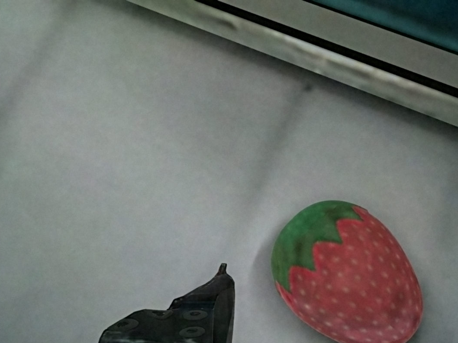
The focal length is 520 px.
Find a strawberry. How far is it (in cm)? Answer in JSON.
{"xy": [342, 260], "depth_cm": 18.1}
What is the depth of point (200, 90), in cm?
25.5
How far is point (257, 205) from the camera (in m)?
0.234
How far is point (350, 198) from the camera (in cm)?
23.2
